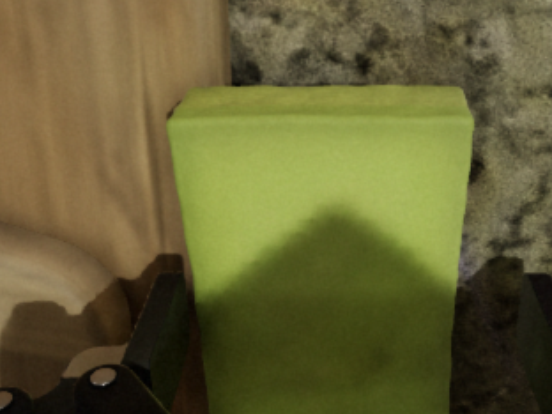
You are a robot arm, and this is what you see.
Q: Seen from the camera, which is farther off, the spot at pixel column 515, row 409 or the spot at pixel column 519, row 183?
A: spot at pixel column 515, row 409
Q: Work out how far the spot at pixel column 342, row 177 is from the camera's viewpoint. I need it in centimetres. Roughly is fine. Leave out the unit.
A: 16
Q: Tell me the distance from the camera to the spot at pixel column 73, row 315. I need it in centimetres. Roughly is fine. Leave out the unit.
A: 20
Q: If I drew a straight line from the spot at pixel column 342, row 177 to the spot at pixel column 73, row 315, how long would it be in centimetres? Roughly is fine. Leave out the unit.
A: 9
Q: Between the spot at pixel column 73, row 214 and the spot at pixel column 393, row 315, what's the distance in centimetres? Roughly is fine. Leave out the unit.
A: 9
